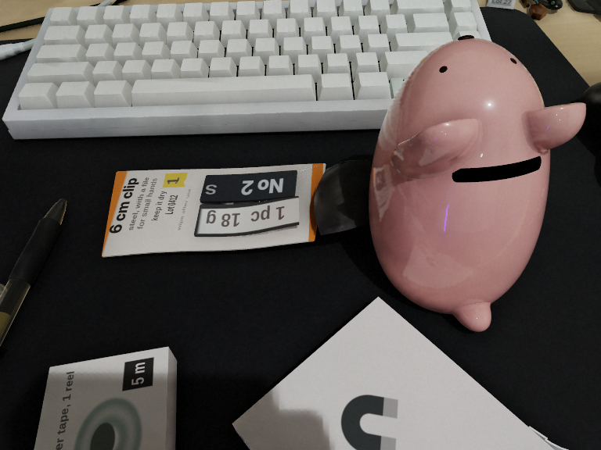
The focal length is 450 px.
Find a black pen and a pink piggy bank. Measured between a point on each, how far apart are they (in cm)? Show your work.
Black pen: pixel (23, 274), depth ≈ 22.0 cm
Pink piggy bank: pixel (458, 187), depth ≈ 16.5 cm
Gap in the image plane ≈ 19.7 cm
Depth gap = 22.0 − 16.5 = 5.5 cm
Straight-line distance = √(gap in the image plane² + depth gap²) = √(19.7² + 5.5²) = 20.5 cm
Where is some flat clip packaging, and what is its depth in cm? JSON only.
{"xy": [212, 220], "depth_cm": 24.0}
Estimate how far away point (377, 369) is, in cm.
18.5
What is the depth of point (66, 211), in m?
0.259
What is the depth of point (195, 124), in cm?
28.7
